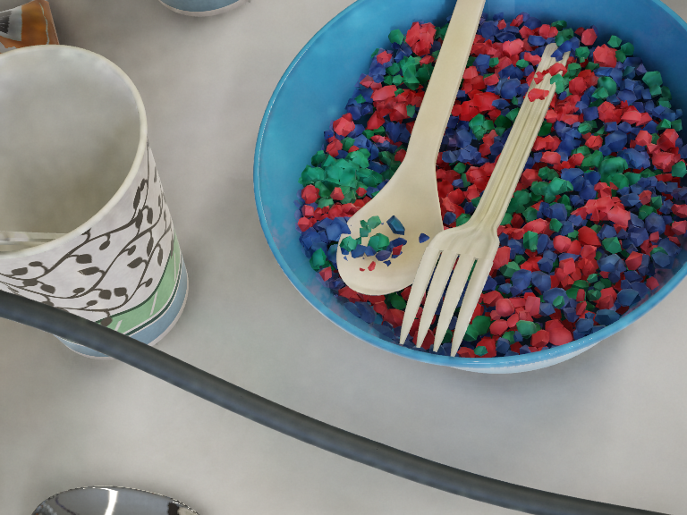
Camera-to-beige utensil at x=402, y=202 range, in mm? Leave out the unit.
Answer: 613
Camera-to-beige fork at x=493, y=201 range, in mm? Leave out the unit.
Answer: 591
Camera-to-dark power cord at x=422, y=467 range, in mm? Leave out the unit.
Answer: 527
